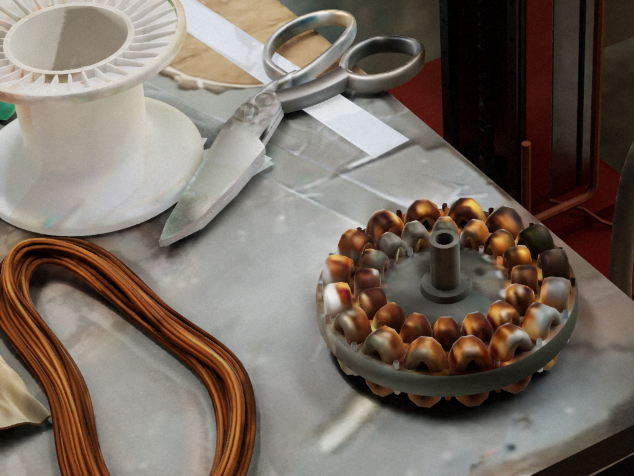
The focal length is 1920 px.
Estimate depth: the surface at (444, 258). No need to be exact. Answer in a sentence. From the viewpoint of this photo, the surface at (444, 258) is 98 cm away.
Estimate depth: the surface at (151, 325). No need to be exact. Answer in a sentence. From the viewpoint of this photo, the surface at (151, 325) is 103 cm away.
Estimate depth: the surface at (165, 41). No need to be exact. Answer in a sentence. From the viewpoint of this photo, the surface at (165, 41) is 108 cm away.
